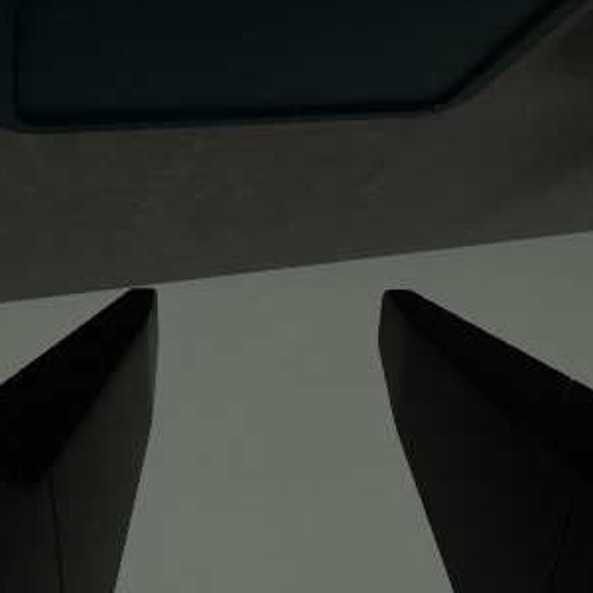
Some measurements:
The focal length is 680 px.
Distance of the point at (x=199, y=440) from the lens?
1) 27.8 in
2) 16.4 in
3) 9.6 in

1)

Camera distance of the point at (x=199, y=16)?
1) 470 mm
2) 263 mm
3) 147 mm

2)

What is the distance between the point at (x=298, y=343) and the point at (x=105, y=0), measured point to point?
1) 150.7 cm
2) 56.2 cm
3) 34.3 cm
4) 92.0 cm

2)

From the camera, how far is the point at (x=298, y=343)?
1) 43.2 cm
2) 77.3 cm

2)

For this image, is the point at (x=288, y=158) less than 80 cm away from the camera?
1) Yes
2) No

1)

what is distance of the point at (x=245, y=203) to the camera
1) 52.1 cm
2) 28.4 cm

1)

